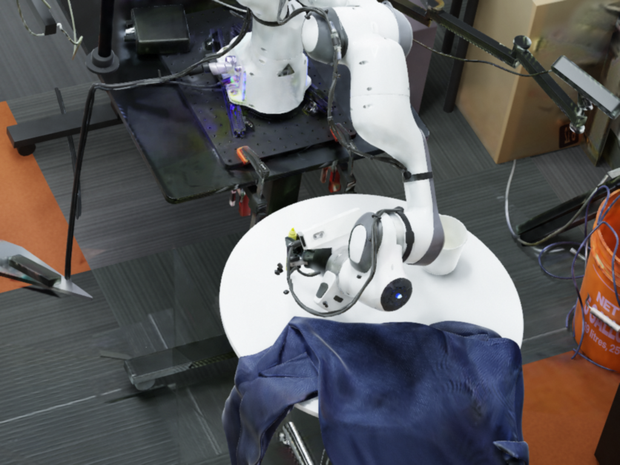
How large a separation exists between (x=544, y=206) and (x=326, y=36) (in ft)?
5.522

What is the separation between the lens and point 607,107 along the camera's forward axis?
14.634ft

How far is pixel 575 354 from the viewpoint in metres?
5.340

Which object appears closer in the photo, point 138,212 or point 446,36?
point 138,212

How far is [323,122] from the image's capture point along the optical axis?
15.445 feet

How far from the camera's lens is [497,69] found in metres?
5.635

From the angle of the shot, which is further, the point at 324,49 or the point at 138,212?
the point at 138,212

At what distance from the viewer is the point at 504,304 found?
4.452 metres

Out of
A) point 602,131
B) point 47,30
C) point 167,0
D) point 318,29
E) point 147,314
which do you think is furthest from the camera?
point 602,131

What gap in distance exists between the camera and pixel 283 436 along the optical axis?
5088mm

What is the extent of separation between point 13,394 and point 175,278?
527 mm

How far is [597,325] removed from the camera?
5.267 m

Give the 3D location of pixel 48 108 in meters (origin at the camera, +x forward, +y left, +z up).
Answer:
(5.714, 0.668, 0.317)

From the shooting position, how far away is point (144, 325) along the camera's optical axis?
526.2 centimetres

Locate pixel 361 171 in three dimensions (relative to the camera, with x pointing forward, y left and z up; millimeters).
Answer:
(5696, -132, 155)

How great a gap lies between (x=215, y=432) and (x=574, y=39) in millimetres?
1353

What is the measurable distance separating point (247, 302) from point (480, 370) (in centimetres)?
47.5
